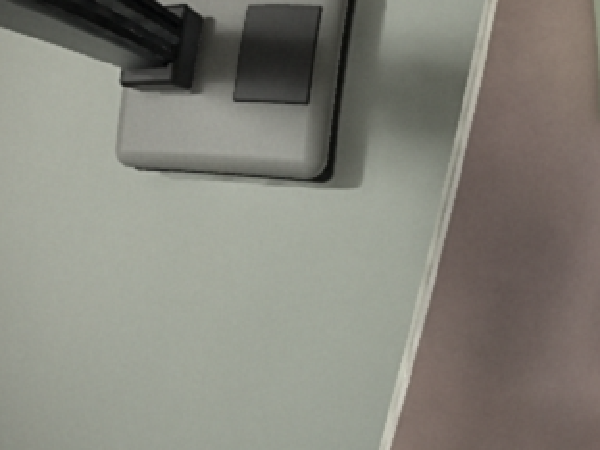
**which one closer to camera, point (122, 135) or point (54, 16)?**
point (54, 16)

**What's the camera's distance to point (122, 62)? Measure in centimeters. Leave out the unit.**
70

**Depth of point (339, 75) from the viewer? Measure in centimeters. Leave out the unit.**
85

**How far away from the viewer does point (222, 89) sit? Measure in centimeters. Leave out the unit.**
81

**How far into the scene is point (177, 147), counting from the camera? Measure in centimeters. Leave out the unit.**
85

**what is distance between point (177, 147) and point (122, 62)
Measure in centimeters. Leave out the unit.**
21

